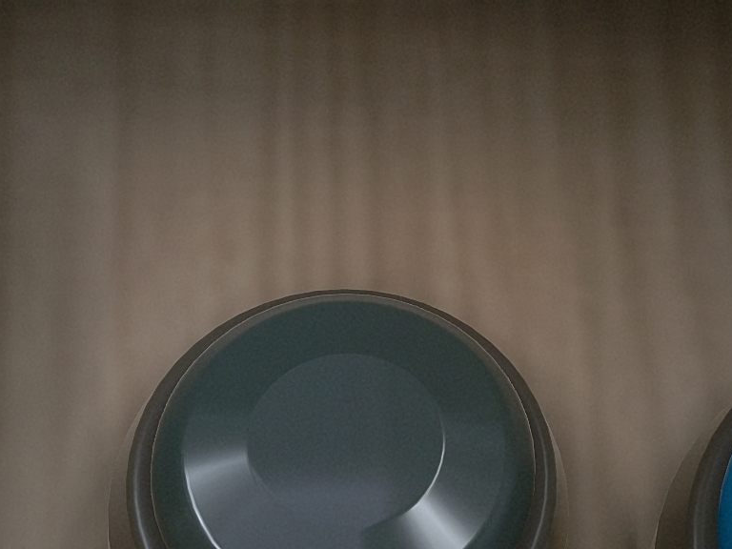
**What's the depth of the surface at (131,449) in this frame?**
The camera is 597 millimetres from the surface at (131,449).

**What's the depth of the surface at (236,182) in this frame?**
The camera is 649 millimetres from the surface at (236,182).

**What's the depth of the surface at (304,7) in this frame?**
The camera is 669 millimetres from the surface at (304,7).

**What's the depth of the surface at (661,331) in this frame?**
The camera is 637 millimetres from the surface at (661,331).

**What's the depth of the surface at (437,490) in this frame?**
The camera is 581 millimetres from the surface at (437,490).

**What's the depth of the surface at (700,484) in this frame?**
The camera is 593 millimetres from the surface at (700,484).

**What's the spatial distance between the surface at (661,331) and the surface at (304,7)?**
Close to 88 millimetres.

